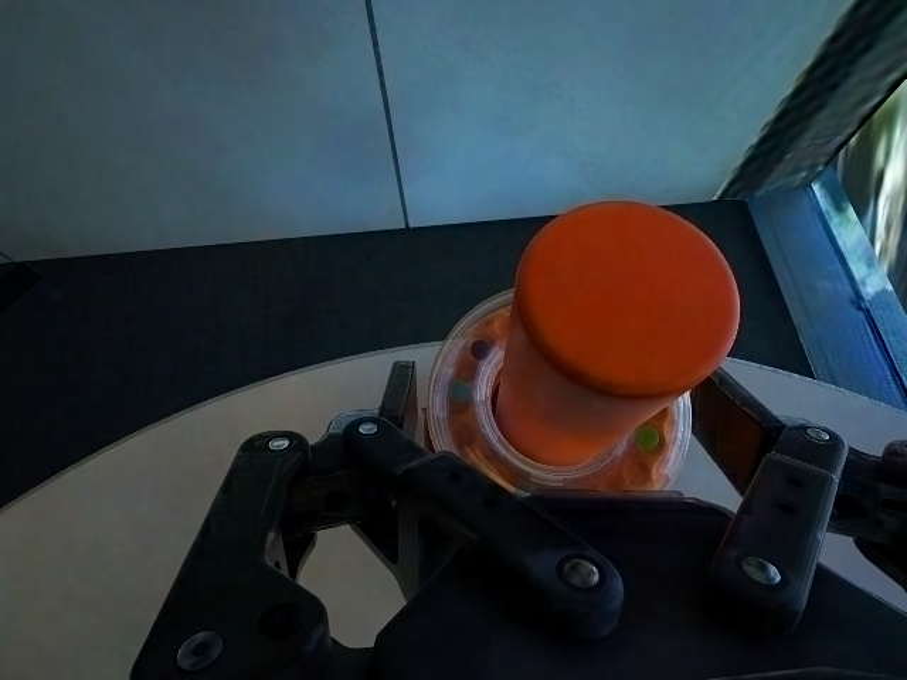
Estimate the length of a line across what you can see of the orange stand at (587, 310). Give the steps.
True size ≈ 3.9 cm
Edge pixels: (535, 236), (658, 411)
Size in pixels = sqrt((658 - 535)^2 + (411 - 236)^2) = 214 px
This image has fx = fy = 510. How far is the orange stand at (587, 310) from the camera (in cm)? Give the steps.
Depth = focal length * true size / size in pixels = 510 * 3.9 / 214 = 9.3 cm
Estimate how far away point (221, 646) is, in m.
0.07
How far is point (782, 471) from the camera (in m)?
0.09
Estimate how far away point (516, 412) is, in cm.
13.2
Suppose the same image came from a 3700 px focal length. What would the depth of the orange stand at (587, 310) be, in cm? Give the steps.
Depth = focal length * true size / size in pixels = 3700 * 3.9 / 214 = 67.4 cm
